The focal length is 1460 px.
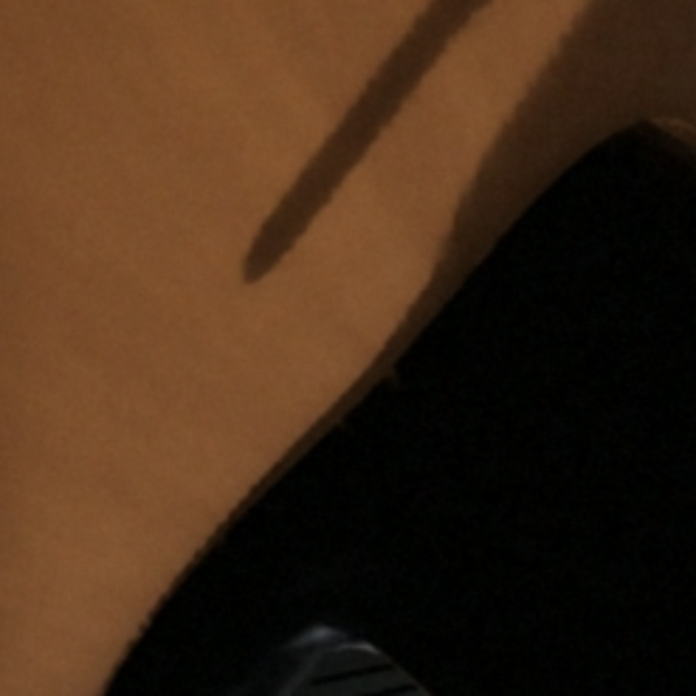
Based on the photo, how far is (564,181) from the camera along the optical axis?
1.000ft

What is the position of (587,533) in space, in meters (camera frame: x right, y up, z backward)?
(0.047, -0.036, -0.282)

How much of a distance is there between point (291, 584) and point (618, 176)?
108 millimetres

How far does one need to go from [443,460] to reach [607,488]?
33mm

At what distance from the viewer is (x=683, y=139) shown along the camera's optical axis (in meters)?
0.320

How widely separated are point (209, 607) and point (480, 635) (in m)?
0.054

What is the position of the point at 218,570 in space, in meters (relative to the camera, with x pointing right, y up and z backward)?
(-0.026, -0.044, -0.290)

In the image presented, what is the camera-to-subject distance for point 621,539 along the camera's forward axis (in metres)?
0.280

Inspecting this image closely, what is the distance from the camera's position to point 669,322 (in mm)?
289

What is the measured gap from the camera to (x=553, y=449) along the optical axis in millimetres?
288

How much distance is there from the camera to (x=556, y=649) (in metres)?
0.278

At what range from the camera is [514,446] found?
0.955ft

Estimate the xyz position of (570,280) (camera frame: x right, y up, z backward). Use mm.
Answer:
(45, 14, -297)

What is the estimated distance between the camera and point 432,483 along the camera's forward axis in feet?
0.959

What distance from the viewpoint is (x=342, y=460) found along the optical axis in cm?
29.5
